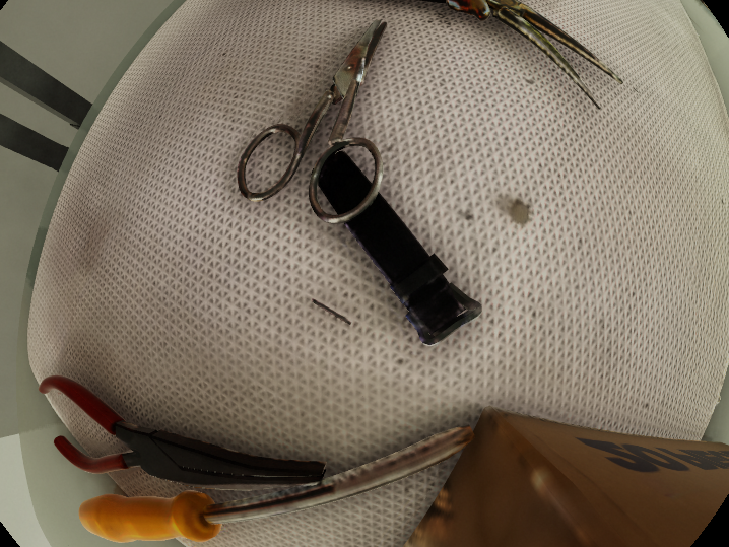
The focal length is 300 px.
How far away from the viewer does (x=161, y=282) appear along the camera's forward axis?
0.303 feet

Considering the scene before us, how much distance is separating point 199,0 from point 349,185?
7.04 inches

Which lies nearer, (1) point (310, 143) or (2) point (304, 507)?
(2) point (304, 507)

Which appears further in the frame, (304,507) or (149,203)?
(149,203)

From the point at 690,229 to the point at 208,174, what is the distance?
0.196 meters

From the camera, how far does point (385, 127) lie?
89mm

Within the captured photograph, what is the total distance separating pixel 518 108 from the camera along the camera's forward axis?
0.085 meters

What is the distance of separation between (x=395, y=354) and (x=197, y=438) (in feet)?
0.255

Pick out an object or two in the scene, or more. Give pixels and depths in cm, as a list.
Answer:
- black watch strap [429,294]: 7.6 cm
- orange handled screwdriver [206,521]: 6.8 cm
- small silver scissors [359,65]: 8.7 cm

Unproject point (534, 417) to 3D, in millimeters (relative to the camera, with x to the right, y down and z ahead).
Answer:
(50, 42, 72)

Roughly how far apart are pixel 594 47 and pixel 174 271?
0.680 ft

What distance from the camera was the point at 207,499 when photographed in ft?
0.251

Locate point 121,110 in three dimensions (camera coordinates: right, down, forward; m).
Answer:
(-0.130, -0.087, 0.107)

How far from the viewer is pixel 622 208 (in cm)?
7.8

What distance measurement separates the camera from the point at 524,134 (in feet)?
0.275

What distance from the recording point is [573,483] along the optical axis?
0.031 meters

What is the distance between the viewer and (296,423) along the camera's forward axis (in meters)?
0.083
